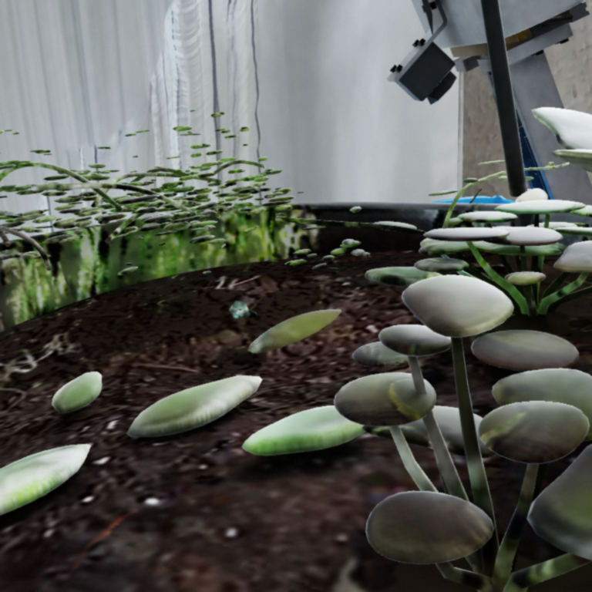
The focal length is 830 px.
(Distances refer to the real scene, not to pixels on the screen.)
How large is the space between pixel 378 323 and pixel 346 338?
0.034 ft

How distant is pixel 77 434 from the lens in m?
0.170

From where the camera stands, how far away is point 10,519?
0.138 m

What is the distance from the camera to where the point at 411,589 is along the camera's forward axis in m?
0.112

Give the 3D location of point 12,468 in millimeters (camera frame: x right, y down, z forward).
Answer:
(-49, 30, 143)

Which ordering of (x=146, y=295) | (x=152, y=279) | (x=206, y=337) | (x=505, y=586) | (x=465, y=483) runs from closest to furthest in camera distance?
1. (x=505, y=586)
2. (x=465, y=483)
3. (x=206, y=337)
4. (x=146, y=295)
5. (x=152, y=279)

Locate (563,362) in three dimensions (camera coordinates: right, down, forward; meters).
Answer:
(0.055, 0.014, 0.171)

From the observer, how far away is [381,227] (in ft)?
0.877

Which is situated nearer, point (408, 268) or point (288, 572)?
point (288, 572)

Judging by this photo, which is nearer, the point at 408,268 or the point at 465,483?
the point at 465,483

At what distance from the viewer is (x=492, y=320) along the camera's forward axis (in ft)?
0.289

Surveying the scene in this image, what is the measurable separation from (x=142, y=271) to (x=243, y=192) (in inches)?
1.84

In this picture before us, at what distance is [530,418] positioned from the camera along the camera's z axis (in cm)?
8.9

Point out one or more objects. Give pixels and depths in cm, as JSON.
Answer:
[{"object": "loose green succulent leaf", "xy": [281, 435], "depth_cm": 14.4}, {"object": "slender loose leaf", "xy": [19, 482], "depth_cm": 13.9}, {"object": "short loose leaf", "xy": [63, 398], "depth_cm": 17.8}, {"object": "olive fallen leaf", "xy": [287, 332], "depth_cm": 23.0}]

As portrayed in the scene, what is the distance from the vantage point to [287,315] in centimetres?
24.3

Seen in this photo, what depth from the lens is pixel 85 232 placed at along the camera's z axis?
0.899 feet

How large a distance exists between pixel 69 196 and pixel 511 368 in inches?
5.80

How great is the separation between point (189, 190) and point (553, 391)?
207 mm
